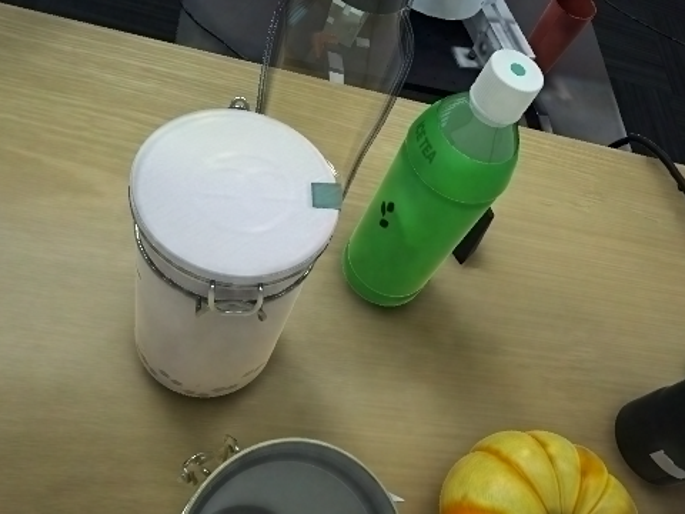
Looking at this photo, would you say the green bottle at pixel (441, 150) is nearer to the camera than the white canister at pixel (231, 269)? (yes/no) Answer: No
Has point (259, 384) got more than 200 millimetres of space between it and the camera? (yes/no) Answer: Yes
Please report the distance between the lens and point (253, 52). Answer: 684 millimetres
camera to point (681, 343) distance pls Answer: 522 millimetres
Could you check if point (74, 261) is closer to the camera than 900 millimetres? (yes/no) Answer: Yes
